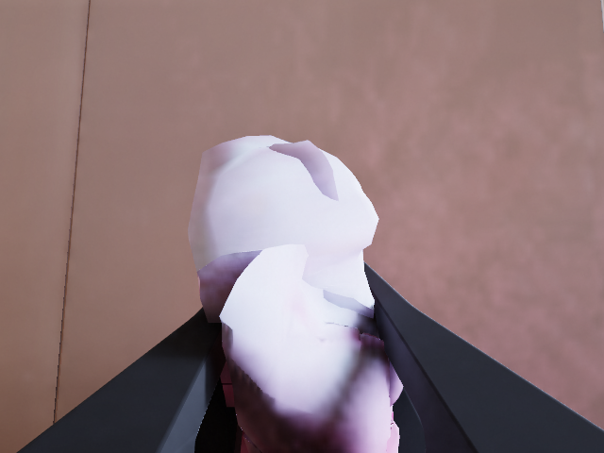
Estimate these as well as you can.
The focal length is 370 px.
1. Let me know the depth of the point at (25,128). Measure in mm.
roughly 227mm
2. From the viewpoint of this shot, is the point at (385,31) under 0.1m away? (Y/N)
N
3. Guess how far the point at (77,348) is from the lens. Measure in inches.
roughly 7.7in
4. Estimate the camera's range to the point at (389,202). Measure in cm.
roughly 15.9cm
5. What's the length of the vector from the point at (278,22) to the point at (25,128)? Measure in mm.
roughly 167mm
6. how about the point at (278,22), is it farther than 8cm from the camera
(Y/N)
Y
